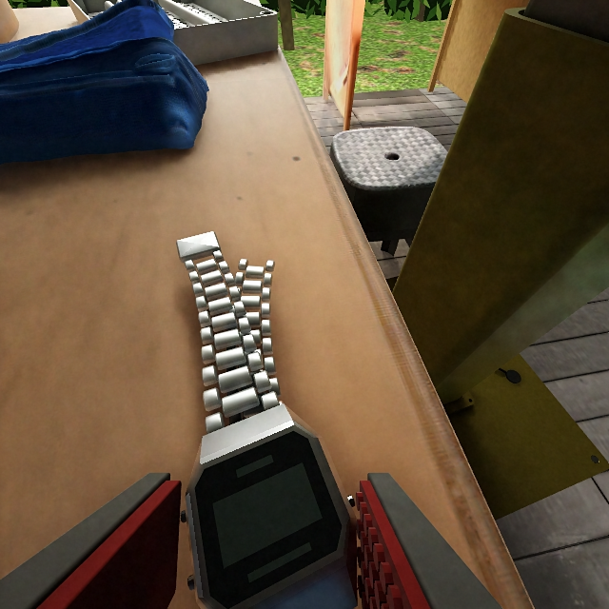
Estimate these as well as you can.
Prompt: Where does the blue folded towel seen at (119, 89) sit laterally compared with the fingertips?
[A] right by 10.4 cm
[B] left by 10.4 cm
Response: [B]

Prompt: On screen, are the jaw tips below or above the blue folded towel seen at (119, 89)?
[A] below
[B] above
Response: [A]

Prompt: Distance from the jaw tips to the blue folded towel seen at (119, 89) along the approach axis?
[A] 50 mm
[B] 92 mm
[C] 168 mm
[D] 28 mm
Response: [B]

